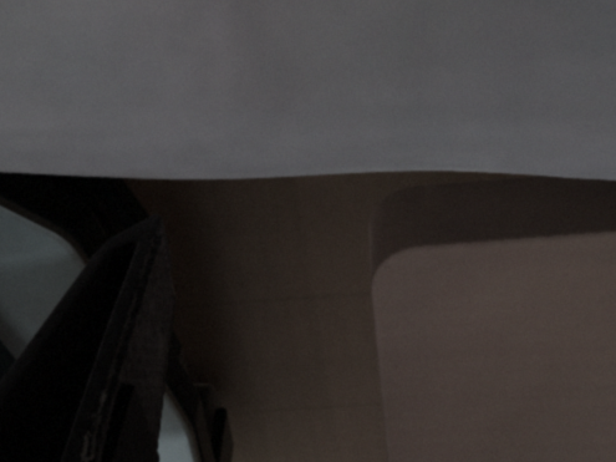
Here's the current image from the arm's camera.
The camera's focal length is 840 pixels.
Checking: how far is pixel 329,404 from my camera right now? [metres] A rough figure will do. Just the number.
Answer:
1.06
Need depth of pixel 386,201 from the camera. [metres] A rough figure will do. Just the number.
Answer:
0.30
What is the depth value of pixel 534,304? [metres] A rough figure will do. Just the number.
Answer:
0.28
What's the as-the-crow-flies distance from pixel 464,358 to pixel 186,297? [metres] A rough figure will do. Just the number.
Answer:
0.68
What's the distance to pixel 471,389 from the camera position? [metres] A rough figure will do. Just the number.
Answer:
0.31
From pixel 329,404, how far is pixel 609,335? [metres] A rough figure will do. Just the number.
Answer:
0.80
